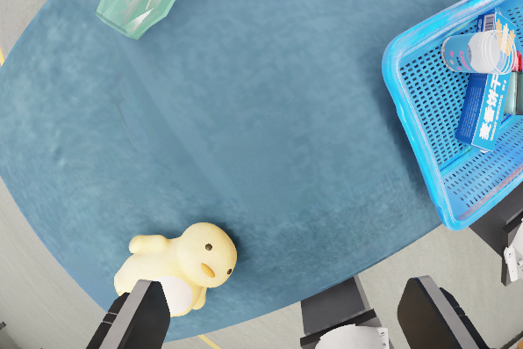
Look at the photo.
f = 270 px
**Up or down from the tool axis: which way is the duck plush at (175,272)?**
For pointing at the duck plush at (175,272), the required vertical shift in the end effector's frame is down.

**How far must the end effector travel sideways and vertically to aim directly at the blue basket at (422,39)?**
0.149 meters right and 0.123 meters up in the end effector's frame.

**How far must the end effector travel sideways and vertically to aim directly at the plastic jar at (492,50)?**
0.265 meters right and 0.132 meters up in the end effector's frame.

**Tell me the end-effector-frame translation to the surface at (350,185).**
The fingertips will meet the surface at (350,185) after a gripper-frame move of 0.111 meters right, 0.074 meters down and 0.287 meters forward.

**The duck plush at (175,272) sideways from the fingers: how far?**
Approximately 0.138 meters left.

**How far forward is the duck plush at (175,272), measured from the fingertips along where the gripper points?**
0.209 meters forward.

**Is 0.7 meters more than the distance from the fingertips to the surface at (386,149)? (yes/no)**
yes

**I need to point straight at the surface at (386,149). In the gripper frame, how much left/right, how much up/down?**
To line the gripper up with the surface at (386,149) in its own frame, it should move 0.162 meters right and 0.019 meters down.

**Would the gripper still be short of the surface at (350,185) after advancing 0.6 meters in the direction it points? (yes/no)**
no

